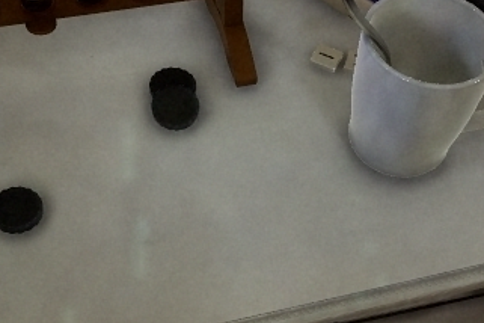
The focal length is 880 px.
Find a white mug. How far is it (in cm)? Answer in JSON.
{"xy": [427, 68], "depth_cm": 58.6}
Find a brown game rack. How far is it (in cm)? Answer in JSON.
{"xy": [36, 17], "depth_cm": 57.2}
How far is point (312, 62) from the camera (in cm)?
63.2
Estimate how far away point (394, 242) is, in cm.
55.4
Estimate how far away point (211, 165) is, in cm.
57.8
